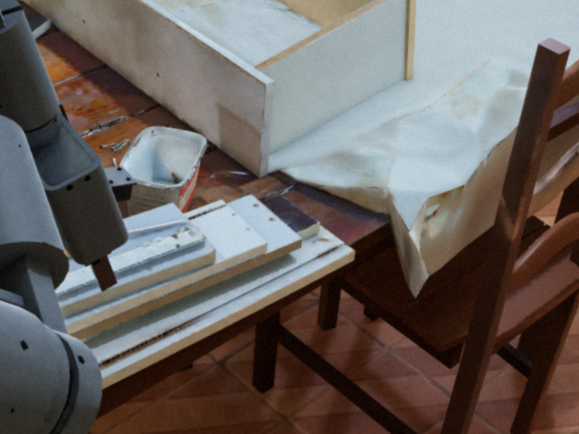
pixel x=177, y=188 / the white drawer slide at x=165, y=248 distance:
0.12m
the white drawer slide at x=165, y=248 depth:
1.12m
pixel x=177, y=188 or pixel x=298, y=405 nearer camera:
pixel x=177, y=188
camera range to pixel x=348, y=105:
1.51m
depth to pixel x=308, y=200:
1.34m
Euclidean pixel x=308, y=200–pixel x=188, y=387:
0.91m
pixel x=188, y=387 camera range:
2.14m
